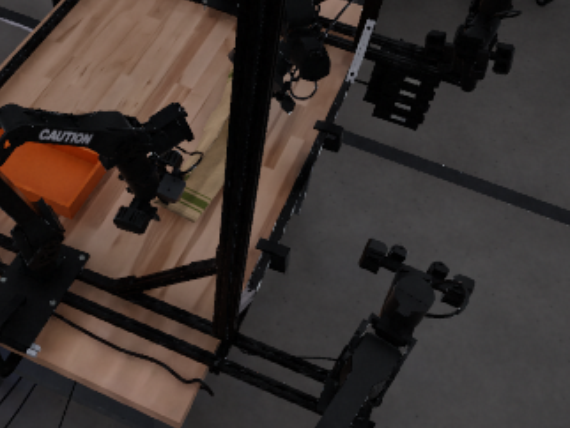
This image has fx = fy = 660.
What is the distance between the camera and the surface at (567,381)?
219 cm
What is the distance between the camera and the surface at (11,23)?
283 cm
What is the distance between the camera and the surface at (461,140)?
275 cm
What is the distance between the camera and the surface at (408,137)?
272 cm
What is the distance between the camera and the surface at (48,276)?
118 cm
